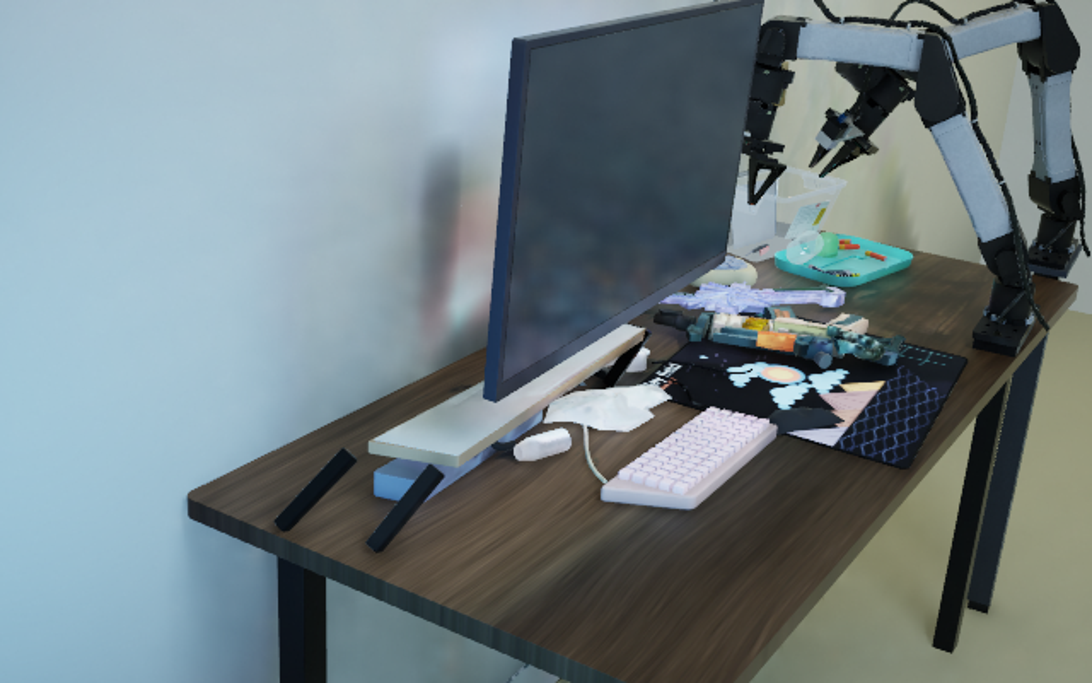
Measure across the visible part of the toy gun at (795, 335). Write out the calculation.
Real span ≈ 35.8 cm
Edge pixels: (653, 322), (900, 346)
Span in the image = √((900 - 653)² + (346 - 322)²) = 248 px
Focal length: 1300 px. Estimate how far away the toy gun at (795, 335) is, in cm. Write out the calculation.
Depth = focal length × real span / span in the image = 1300 × 35.8 / 248 = 187.7 cm
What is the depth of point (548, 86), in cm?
124.1
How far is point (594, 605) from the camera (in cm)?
124.9
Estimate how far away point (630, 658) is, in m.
1.17
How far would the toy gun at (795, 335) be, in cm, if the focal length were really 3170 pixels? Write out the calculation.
Depth = focal length × real span / span in the image = 3170 × 35.8 / 248 = 457.6 cm
